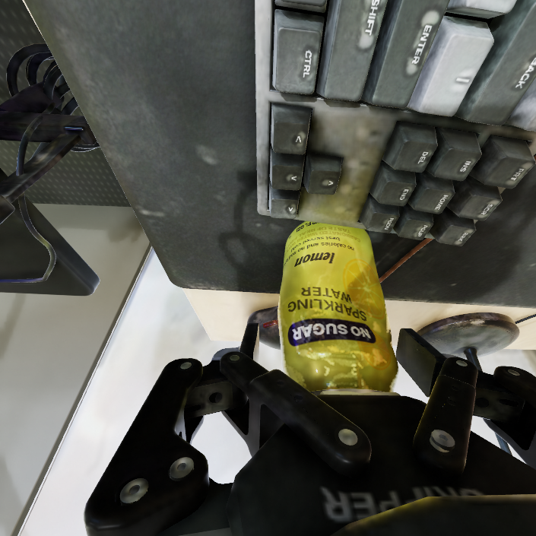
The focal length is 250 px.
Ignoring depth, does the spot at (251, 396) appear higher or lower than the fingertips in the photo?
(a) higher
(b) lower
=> (b)
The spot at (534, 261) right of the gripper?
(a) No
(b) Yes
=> (b)
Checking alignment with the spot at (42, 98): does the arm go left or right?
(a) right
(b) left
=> (b)
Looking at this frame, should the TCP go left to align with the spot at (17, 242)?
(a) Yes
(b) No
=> (a)
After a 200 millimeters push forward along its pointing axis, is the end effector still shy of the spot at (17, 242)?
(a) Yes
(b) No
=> (b)
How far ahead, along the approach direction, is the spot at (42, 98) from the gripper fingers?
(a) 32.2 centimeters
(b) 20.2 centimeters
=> (b)
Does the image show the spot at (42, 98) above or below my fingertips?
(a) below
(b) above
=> (b)
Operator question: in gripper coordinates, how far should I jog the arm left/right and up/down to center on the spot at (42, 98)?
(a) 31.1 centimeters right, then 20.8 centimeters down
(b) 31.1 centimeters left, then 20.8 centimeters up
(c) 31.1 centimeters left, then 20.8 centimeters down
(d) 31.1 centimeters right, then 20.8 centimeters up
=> (b)
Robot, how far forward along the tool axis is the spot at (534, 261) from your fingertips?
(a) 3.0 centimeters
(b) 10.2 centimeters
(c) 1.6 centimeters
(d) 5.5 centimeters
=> (d)
